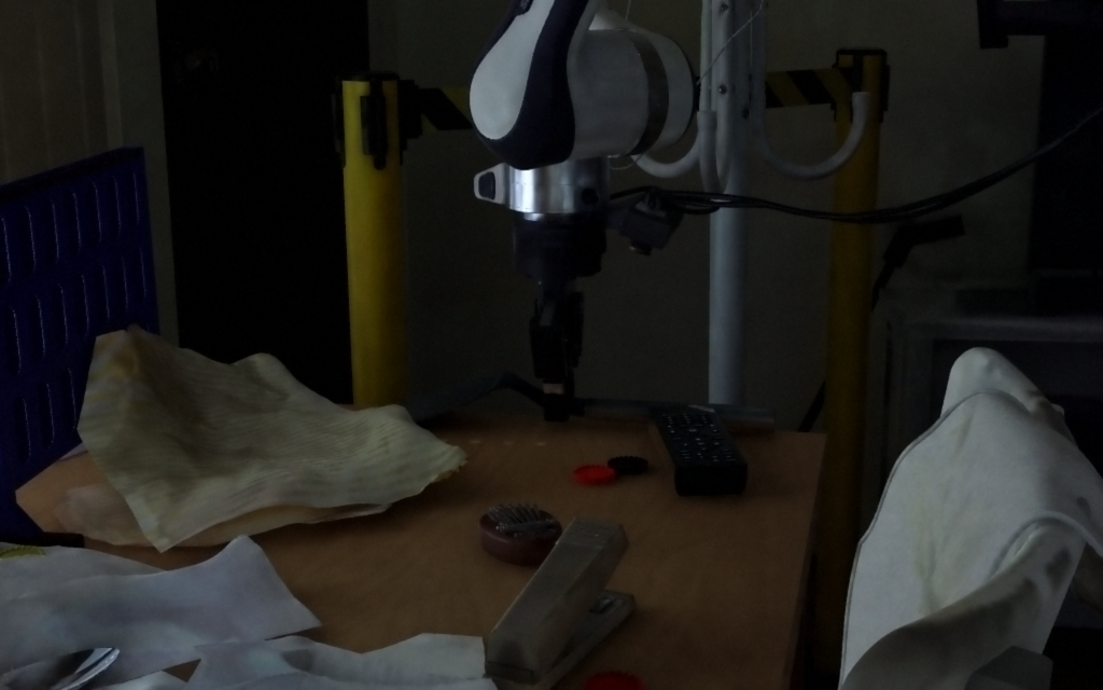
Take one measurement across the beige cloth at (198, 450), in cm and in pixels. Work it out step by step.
Real size ≈ 24.5 cm
Edge pixels: (78, 423), (404, 498)
Size in pixels = √((404 - 78)² + (498 - 423)²) = 335 px
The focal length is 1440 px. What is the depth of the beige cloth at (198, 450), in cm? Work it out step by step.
Distance = focal length × real size / size in pixels = 1440 × 24.5 / 335 = 105.3 cm
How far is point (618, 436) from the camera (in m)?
1.22
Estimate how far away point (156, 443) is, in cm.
105.5
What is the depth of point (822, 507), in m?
2.21
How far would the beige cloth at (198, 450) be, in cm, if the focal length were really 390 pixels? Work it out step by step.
Distance = focal length × real size / size in pixels = 390 × 24.5 / 335 = 28.5 cm
